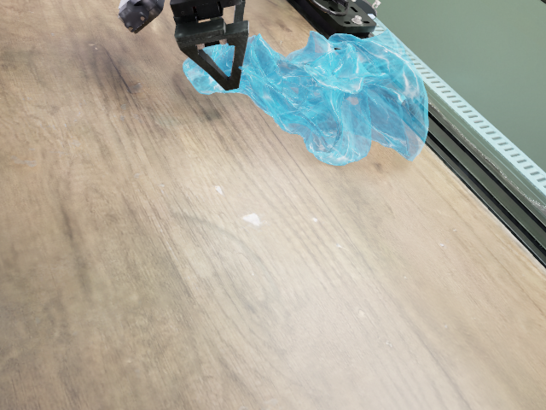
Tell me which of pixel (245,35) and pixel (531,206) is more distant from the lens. pixel (531,206)
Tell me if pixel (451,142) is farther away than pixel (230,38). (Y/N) Y
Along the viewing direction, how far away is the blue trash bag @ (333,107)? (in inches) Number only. 20.1
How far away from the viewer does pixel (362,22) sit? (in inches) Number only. 29.3
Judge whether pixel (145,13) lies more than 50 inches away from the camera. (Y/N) N
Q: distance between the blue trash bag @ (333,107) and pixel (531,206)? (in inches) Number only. 10.1
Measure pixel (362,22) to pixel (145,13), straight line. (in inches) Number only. 13.5
